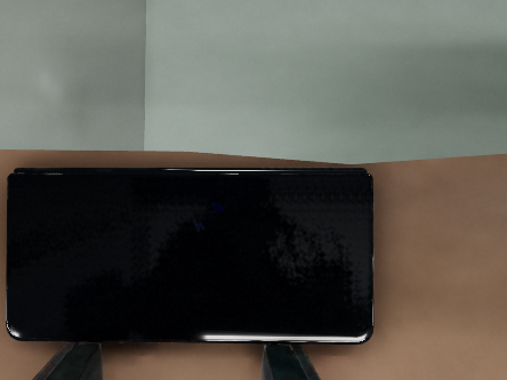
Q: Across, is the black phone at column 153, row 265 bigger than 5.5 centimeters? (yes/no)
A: Yes.
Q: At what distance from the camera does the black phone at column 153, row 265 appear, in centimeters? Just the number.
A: 14.5
